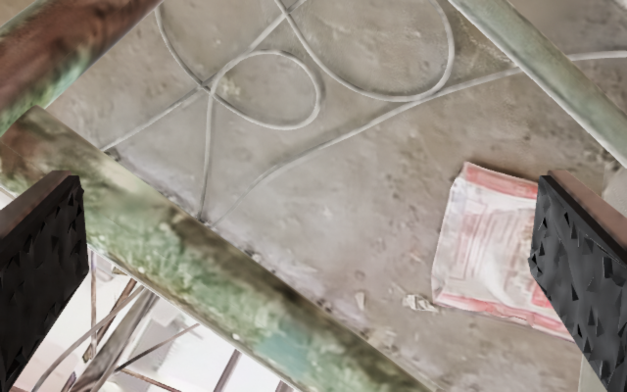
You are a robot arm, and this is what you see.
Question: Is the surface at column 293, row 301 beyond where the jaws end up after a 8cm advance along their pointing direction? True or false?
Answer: true

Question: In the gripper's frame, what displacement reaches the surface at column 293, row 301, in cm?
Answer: 0.9cm to the left / 11.1cm down / 18.2cm forward

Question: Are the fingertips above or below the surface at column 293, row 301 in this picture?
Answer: above

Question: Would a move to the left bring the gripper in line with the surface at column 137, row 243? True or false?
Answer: true

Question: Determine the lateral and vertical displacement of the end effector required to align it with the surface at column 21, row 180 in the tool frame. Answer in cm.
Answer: 13.0cm to the left / 4.5cm down

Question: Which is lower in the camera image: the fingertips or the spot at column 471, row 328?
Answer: the spot at column 471, row 328

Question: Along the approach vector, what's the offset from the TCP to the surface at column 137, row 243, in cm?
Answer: about 17.0cm

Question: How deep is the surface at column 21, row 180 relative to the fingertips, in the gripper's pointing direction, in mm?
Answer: about 171mm

